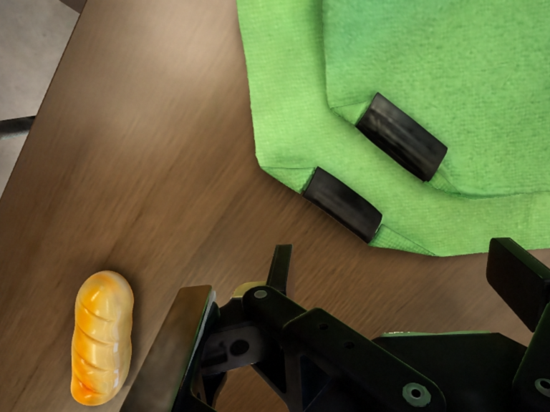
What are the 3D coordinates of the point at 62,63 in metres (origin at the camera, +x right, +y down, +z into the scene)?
(-0.104, -0.071, 0.187)

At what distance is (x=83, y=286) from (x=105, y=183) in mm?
61

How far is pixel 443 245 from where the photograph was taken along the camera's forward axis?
199mm

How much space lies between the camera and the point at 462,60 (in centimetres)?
16.4

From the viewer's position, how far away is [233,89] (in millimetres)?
183

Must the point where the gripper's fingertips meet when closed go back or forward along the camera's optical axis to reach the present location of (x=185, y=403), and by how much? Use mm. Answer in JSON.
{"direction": "back", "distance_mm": 89}

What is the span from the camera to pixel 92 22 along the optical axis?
0.18 metres

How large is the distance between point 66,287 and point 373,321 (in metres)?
0.20

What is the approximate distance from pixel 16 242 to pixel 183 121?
0.13 m

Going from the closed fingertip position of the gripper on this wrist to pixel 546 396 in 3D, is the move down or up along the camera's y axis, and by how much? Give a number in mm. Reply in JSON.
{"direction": "down", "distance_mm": 16}

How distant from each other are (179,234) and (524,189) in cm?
19.9

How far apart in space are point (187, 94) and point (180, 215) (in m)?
0.07

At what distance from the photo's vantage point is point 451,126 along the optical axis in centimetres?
17.5

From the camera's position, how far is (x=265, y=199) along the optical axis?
0.20m

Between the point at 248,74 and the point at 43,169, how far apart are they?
0.413 ft

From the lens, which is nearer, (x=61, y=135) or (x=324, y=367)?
(x=324, y=367)

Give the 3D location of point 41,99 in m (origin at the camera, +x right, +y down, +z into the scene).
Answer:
(-0.566, -0.260, 0.930)

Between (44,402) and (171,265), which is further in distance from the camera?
(44,402)

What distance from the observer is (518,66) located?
6.38 inches

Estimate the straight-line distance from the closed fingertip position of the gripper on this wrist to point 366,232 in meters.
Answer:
0.03

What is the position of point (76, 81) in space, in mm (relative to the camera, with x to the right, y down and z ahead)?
(-99, -63, 189)

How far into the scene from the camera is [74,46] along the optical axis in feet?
0.60

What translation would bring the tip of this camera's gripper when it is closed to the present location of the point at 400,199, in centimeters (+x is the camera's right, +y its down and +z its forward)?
(1.8, -2.3, 2.9)

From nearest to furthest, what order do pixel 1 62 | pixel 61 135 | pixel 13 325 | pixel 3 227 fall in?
pixel 61 135
pixel 3 227
pixel 13 325
pixel 1 62

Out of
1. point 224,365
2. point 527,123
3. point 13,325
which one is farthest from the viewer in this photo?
point 13,325

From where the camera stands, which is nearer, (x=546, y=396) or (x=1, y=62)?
(x=546, y=396)

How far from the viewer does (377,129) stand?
0.576 ft
